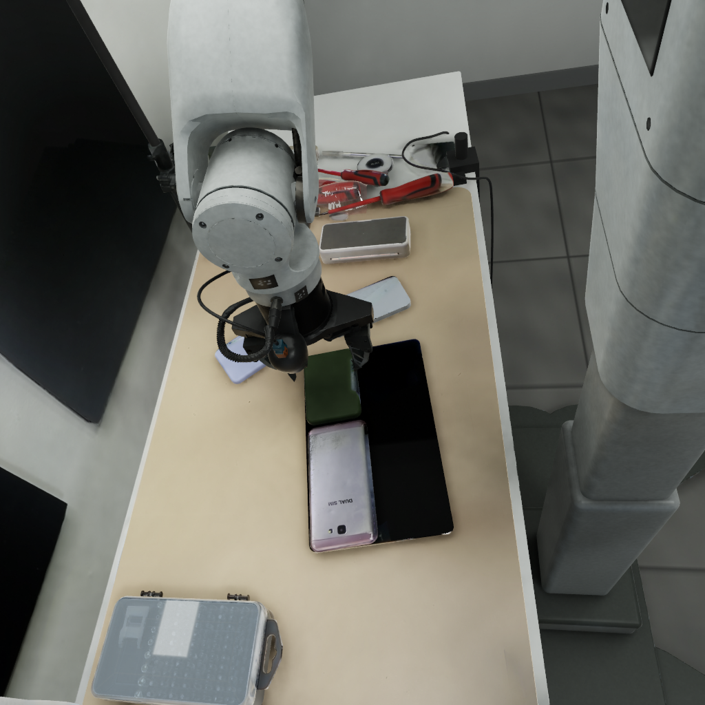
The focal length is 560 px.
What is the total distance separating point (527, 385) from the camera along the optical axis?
146.4cm

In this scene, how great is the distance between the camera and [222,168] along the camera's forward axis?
1.373 feet

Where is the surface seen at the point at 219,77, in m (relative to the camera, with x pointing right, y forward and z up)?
(-0.094, 0.392, 0.194)

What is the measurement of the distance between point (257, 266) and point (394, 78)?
2.02 meters

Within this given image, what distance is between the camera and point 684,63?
0.21 m

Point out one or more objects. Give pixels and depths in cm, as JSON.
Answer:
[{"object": "black tablet", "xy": [407, 465], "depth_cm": 60.9}, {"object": "red screwdriver", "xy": [446, 180], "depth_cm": 83.1}, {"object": "translucent case", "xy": [228, 664], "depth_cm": 49.6}, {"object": "dark green slab", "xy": [337, 401], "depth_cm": 66.0}]

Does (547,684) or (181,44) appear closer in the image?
(181,44)

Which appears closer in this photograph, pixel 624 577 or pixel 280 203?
pixel 280 203

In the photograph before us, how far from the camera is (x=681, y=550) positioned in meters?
1.18

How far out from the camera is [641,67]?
0.851ft

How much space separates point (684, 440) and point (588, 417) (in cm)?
9.9

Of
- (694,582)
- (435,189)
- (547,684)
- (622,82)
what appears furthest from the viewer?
(694,582)

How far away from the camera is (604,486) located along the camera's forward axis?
2.034ft

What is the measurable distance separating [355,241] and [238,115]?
39.0 cm

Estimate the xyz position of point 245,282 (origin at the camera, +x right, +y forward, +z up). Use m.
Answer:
(-0.092, 0.479, 0.060)

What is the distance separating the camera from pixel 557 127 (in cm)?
202.5

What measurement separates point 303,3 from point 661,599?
1246 mm

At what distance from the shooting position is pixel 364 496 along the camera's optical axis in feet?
1.93
